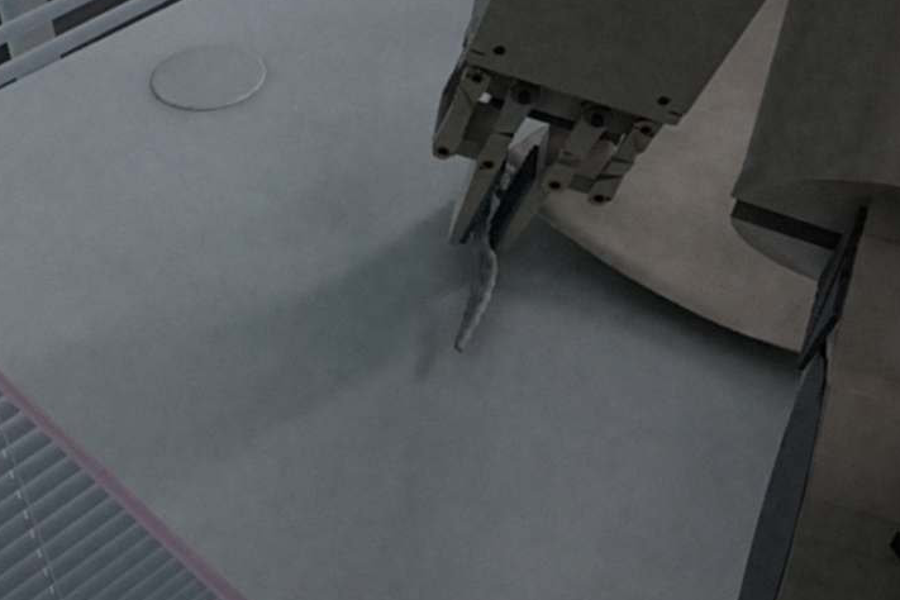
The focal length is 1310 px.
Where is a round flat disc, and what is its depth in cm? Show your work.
Pixel: (195, 81)
Opposite edges: (150, 78), (264, 78)
Size in pixels = 264 - 150 = 114 px
True size: about 6.2 cm
Depth = focal length * true size / size in pixels = 1310 * 6.2 / 114 = 71.2 cm
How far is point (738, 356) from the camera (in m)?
0.531
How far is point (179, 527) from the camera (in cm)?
48.1
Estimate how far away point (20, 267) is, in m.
0.595
